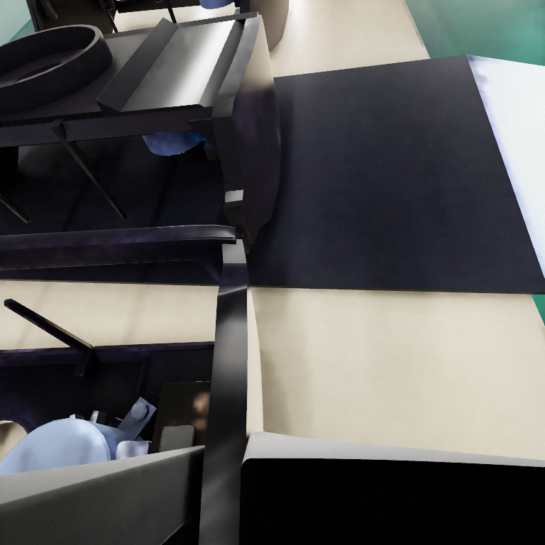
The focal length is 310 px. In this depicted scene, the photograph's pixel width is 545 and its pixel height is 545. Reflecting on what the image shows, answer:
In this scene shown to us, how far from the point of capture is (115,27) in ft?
0.784

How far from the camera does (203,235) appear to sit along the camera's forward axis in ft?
0.293

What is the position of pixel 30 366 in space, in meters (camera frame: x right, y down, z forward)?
(-0.094, 0.037, 0.121)

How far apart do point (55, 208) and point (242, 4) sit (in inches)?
6.78

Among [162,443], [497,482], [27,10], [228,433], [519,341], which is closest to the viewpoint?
[497,482]

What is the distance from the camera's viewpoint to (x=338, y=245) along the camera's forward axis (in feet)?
0.454

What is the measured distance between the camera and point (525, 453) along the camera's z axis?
0.304 ft

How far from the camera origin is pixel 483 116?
0.164 metres

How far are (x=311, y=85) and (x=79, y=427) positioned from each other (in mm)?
221

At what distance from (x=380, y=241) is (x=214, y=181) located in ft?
0.314

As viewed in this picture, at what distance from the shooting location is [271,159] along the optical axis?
0.145 metres

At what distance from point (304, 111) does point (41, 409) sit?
0.199 meters

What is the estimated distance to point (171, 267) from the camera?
14.8cm

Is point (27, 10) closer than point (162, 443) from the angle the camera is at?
No

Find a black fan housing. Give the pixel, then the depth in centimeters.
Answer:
(51, 87), 11.2 centimeters

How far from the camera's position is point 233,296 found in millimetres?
69

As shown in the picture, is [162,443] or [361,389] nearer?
[162,443]

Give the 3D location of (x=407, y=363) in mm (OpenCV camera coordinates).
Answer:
(48, 33, 111)
